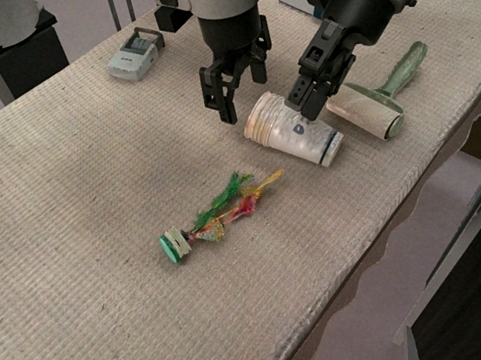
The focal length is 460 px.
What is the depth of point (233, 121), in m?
0.63
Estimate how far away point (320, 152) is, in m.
0.61
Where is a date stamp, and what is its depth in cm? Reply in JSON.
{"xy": [141, 56], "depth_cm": 79.8}
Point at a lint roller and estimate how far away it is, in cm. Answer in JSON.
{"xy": [388, 118], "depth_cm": 63.7}
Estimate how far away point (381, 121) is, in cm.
64.0
